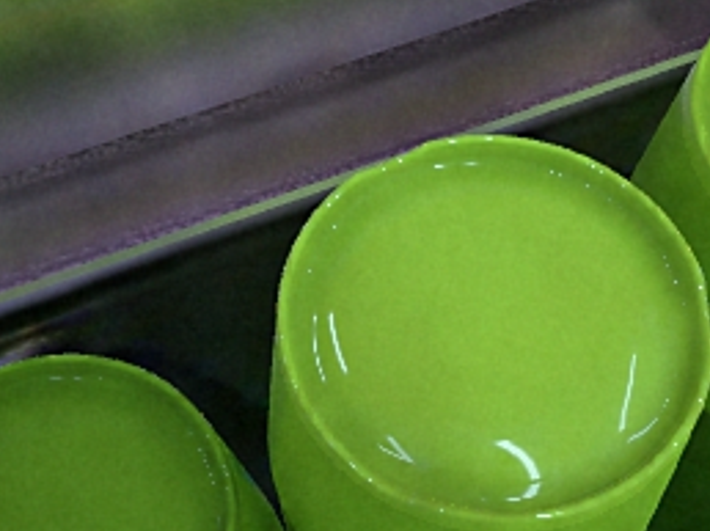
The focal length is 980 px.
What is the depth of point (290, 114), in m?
0.278
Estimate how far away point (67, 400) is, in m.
0.252
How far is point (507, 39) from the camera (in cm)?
28.7
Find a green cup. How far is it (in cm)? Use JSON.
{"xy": [474, 452], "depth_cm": 19.9}
